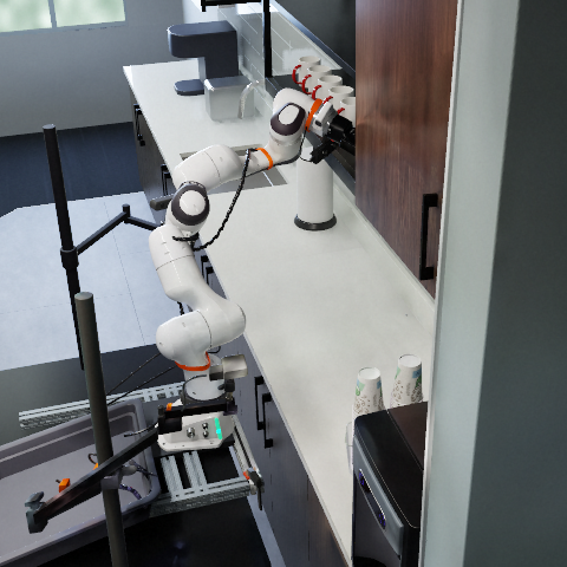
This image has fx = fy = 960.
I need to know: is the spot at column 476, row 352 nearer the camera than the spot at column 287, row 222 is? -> Yes.
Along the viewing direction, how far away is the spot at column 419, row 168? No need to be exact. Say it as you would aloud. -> Two hundred twenty-two centimetres.
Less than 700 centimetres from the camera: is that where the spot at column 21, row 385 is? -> Yes.
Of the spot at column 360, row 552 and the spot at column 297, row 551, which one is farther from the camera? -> The spot at column 297, row 551.
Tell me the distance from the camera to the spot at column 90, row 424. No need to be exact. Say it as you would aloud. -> Two hundred sixty-nine centimetres.
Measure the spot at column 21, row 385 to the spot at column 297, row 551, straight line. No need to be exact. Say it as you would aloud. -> One hundred three centimetres.
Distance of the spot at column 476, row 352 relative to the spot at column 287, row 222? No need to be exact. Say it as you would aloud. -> Two hundred seventy-two centimetres.
